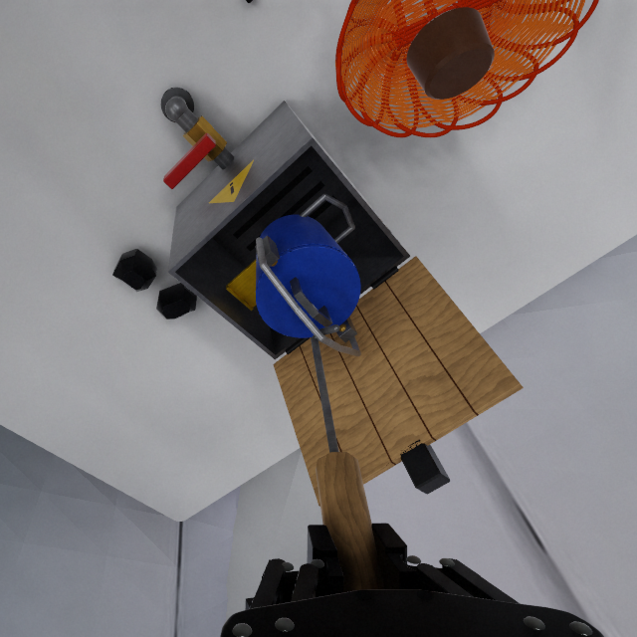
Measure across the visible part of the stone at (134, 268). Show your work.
True size: about 3.6 cm
Endpoints: (119, 258), (153, 281)
Apparent size = sqrt((153 - 119)^2 + (281 - 258)^2) = 41 px
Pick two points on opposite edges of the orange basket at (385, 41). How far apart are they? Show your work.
True size: about 15.2 cm
Endpoints: (335, 68), (548, 68)
Apparent size = 548 - 335 = 213 px
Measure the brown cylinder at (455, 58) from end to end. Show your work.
True size: about 5.8 cm
Endpoints: (430, 19), (473, 85)
Apparent size = sqrt((473 - 430)^2 + (85 - 19)^2) = 79 px
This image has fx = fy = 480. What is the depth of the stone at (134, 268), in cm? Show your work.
Distance from the camera = focal length * true size / apparent size = 480 * 3.6 / 41 = 42.1 cm
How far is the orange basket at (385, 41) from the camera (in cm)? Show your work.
Distance from the camera = focal length * true size / apparent size = 480 * 15.2 / 213 = 34.3 cm
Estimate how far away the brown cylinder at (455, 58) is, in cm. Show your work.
Distance from the camera = focal length * true size / apparent size = 480 * 5.8 / 79 = 35.2 cm
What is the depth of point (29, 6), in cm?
34.1
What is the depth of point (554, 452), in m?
0.421
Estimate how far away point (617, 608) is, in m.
0.334
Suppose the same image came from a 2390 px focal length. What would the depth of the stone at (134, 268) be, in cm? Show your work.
Distance from the camera = focal length * true size / apparent size = 2390 * 3.6 / 41 = 209.9 cm
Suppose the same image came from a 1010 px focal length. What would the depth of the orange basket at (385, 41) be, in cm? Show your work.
Distance from the camera = focal length * true size / apparent size = 1010 * 15.2 / 213 = 72.1 cm
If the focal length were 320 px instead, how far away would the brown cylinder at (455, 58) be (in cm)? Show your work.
Distance from the camera = focal length * true size / apparent size = 320 * 5.8 / 79 = 23.5 cm
